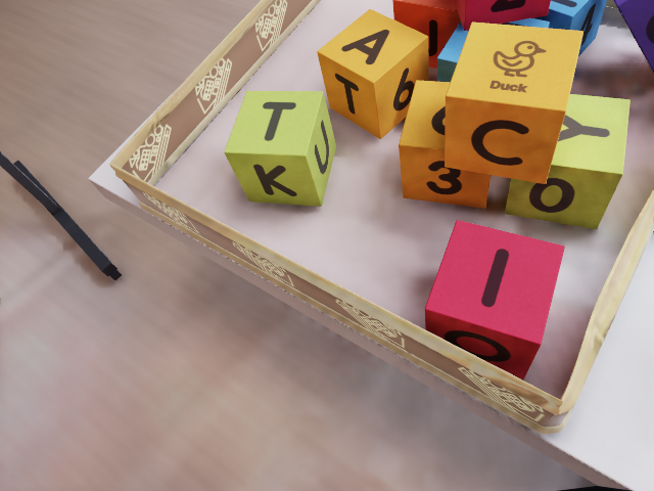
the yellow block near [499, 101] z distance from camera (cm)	22.5
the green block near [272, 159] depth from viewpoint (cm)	30.2
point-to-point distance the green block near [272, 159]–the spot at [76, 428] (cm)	101.4
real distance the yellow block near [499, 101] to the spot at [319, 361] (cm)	89.7
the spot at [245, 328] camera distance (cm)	113.3
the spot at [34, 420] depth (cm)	111.0
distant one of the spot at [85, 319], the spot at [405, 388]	spot at [85, 319]
